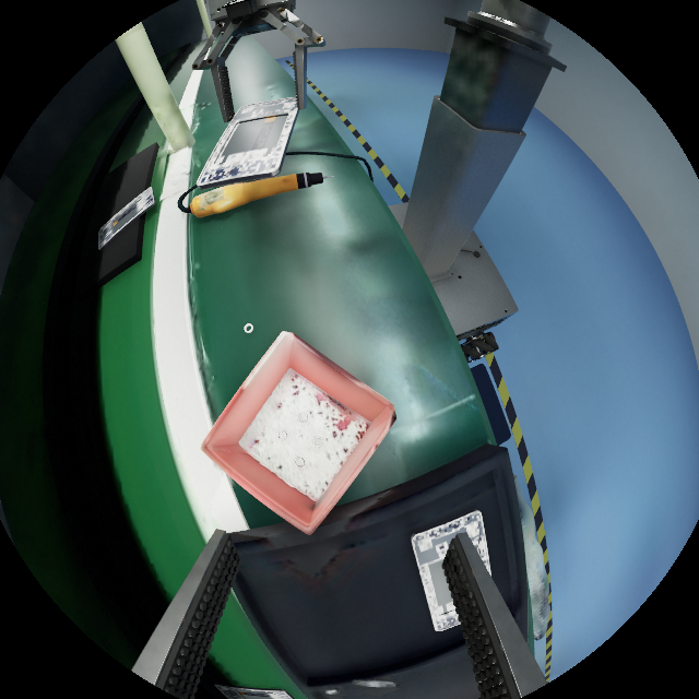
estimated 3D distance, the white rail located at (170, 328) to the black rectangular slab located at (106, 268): 28.4 cm.
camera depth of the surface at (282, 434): 26.8 cm.
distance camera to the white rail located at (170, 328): 29.8 cm.
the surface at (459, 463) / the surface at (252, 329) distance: 27.6 cm.
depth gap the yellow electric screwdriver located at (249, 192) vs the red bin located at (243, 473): 11.9 cm.
